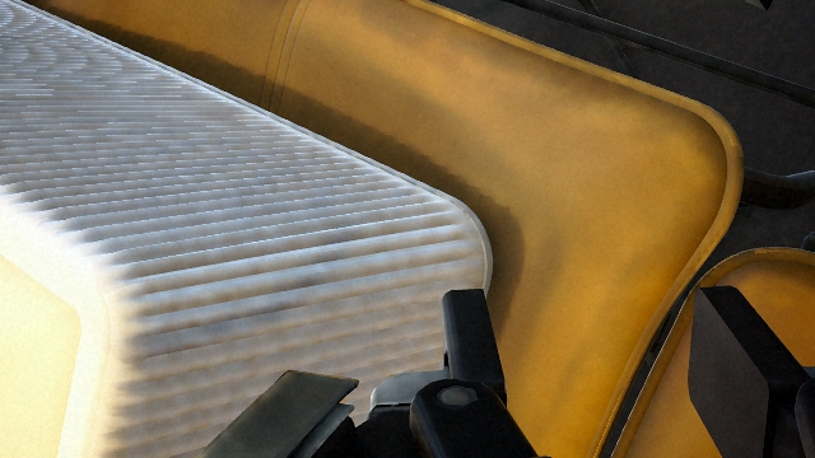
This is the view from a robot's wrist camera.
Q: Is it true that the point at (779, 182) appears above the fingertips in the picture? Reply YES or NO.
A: YES
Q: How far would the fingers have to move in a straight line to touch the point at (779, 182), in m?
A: 0.216m
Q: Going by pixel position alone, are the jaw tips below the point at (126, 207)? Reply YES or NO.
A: YES
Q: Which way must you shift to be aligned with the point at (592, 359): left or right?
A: Right
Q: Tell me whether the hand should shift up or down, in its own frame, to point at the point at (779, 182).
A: Down
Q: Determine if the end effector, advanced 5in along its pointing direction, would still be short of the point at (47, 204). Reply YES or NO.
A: NO
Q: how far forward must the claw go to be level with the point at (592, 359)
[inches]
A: 5.1in
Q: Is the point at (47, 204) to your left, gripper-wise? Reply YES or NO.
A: YES
